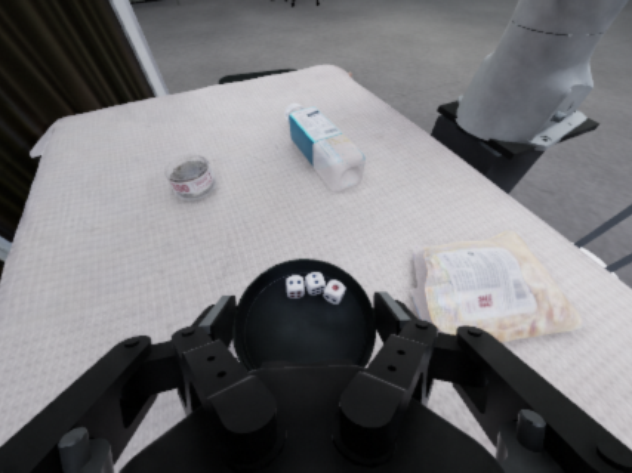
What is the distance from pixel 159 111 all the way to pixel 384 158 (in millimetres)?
456

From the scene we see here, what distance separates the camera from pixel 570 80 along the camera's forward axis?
1.144 feet

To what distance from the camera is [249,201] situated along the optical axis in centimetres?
34.5

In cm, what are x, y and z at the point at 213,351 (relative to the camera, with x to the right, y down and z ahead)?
(-3.3, 3.7, 8.0)

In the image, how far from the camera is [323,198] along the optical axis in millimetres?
350

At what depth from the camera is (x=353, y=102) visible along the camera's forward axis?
51.2 cm

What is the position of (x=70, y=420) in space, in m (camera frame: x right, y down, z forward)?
(-0.061, 0.046, 0.060)

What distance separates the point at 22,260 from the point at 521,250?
55.9 cm

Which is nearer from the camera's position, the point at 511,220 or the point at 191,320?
the point at 191,320

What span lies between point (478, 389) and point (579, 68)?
48.4 centimetres

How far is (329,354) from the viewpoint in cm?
14.1

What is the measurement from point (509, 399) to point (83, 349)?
0.324m

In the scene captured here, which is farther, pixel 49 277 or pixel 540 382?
pixel 49 277

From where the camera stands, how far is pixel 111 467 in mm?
61

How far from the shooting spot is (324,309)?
158 millimetres

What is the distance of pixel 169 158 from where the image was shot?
40.5 cm

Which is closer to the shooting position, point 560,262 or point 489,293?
point 489,293

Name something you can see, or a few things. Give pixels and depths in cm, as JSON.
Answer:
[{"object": "small round jar", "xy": [194, 172], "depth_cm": 33.0}, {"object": "clear plastic bottle", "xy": [324, 138], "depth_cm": 34.8}]
